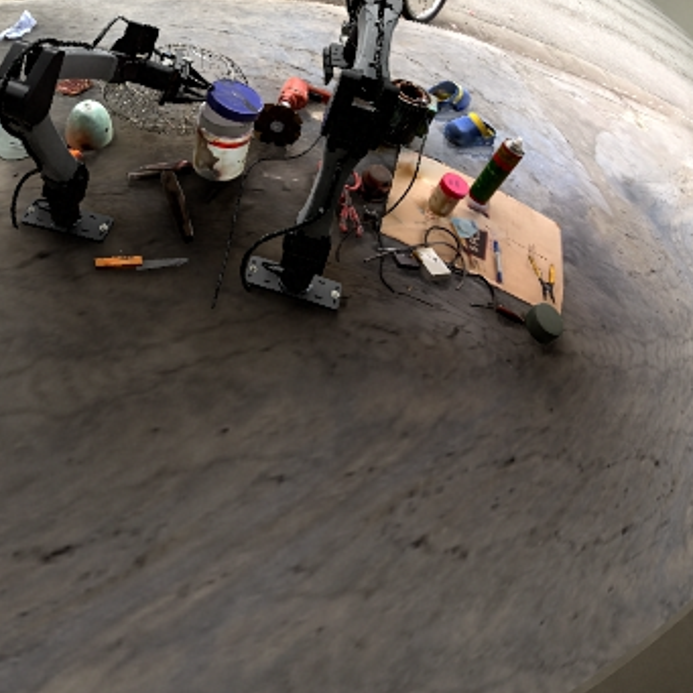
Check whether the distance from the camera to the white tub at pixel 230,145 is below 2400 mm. Yep.
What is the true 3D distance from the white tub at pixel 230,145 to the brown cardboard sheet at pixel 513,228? About 818 mm.
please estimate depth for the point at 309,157 About 1271 mm.
